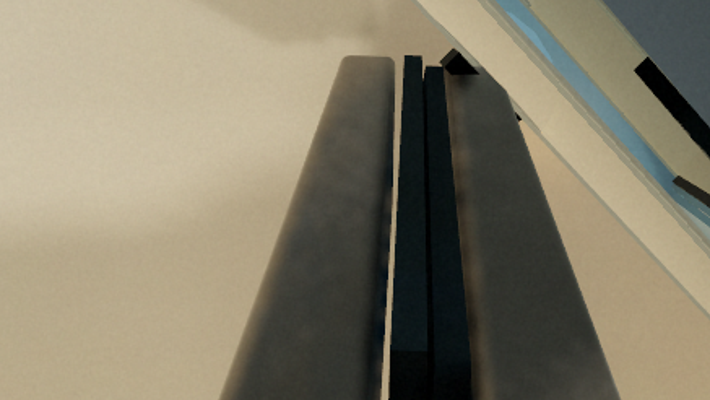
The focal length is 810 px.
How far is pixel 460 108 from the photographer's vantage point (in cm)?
7.5

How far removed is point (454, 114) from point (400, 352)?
0.036 meters

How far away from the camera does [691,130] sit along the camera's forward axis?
0.090 m

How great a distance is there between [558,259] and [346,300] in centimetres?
1.4

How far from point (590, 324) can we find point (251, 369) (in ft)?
0.062

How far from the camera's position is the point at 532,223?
2.19 inches

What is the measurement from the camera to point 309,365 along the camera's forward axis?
0.140ft

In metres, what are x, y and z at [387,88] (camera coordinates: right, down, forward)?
(0.003, -0.011, 0.080)

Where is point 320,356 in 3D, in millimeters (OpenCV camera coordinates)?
(-2, 8, 43)

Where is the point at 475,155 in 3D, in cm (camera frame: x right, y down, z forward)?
(1.0, -0.4, 6.6)

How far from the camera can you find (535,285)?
0.160ft

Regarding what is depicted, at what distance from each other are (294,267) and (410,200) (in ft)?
0.037

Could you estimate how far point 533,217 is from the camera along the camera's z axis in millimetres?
56

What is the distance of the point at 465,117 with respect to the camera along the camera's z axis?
0.073 meters

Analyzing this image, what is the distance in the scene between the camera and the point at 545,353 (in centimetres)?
4.3

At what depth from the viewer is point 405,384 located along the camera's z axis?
4.3 cm
